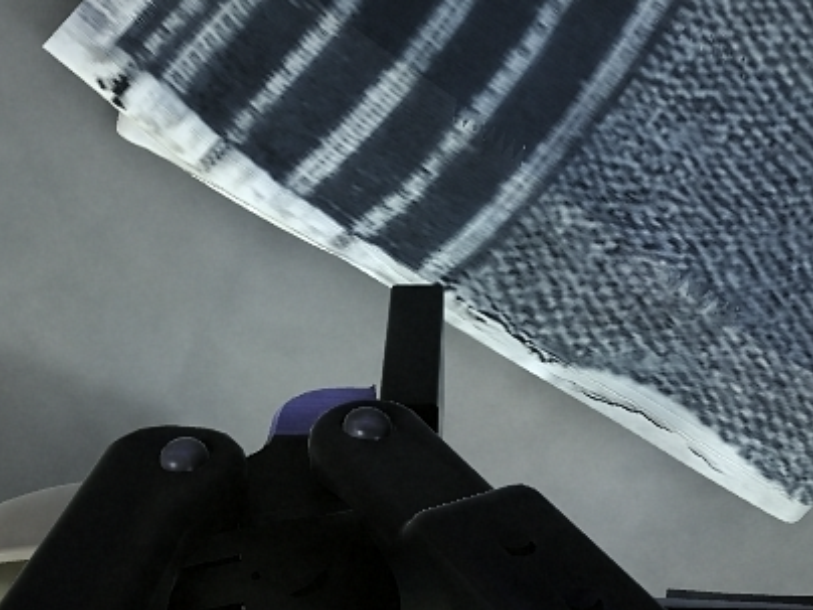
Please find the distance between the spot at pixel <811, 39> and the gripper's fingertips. 12.4 cm
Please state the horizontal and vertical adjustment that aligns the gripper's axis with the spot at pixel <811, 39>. 4.7 cm right; 1.9 cm up
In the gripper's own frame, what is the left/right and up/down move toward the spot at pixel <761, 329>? 4.2 cm right; 5.0 cm down
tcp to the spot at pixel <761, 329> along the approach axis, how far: 10.7 cm
